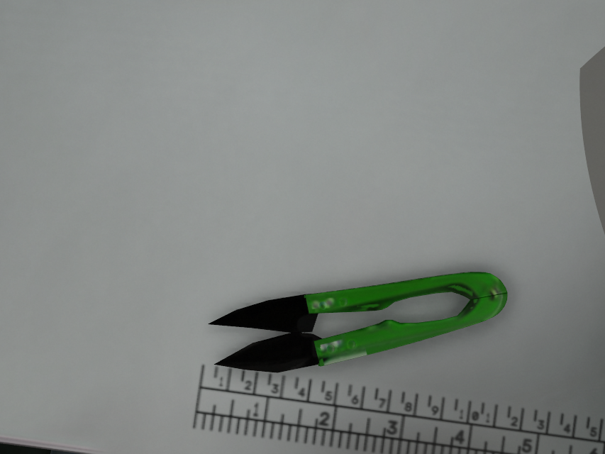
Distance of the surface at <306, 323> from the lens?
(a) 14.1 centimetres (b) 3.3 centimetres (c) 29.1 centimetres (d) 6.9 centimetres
(c) 29.1 centimetres
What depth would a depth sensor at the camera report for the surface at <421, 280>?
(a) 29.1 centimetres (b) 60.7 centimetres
(a) 29.1 centimetres
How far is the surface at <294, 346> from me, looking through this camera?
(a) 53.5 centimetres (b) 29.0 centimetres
(b) 29.0 centimetres
